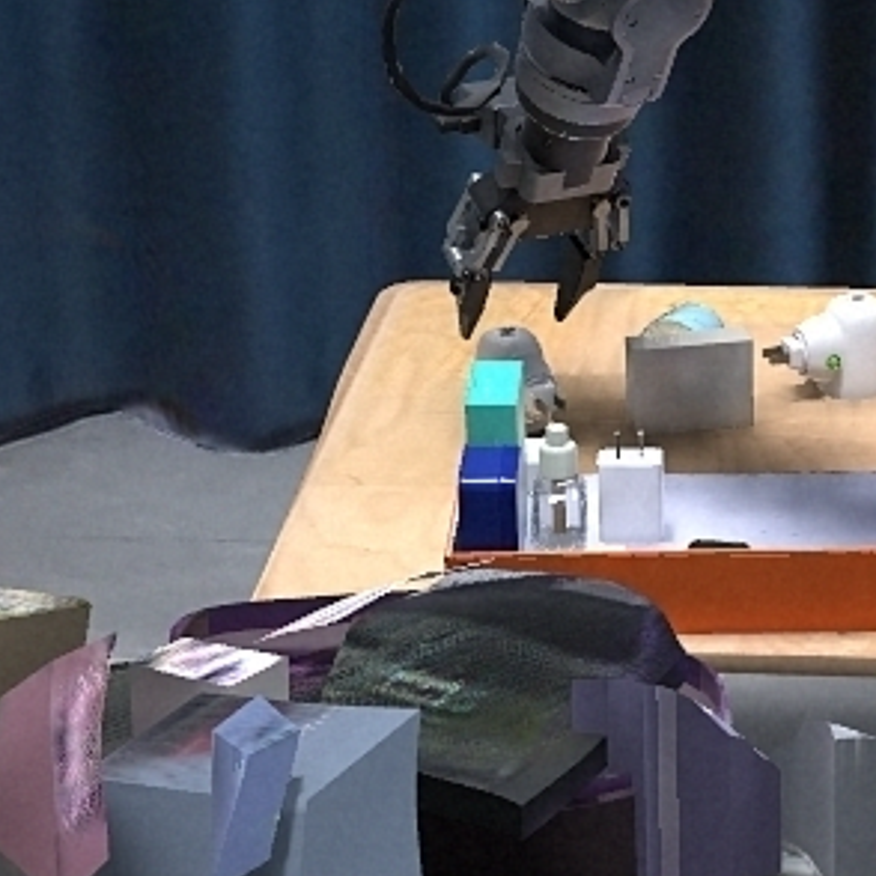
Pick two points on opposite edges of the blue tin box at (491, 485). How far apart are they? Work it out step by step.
Actual size ≈ 5.7 cm
Endpoints: (491, 446), (491, 551)
Size in the image = 551 − 446 = 105 px
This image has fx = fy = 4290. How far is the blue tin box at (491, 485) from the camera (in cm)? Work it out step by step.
Depth = focal length × actual size / size in the image = 4290 × 5.7 / 105 = 232.9 cm
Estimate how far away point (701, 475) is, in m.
2.432
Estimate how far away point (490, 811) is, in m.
1.775
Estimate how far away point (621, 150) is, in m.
2.406
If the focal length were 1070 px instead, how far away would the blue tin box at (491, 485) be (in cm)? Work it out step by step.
Depth = focal length × actual size / size in the image = 1070 × 5.7 / 105 = 58.1 cm
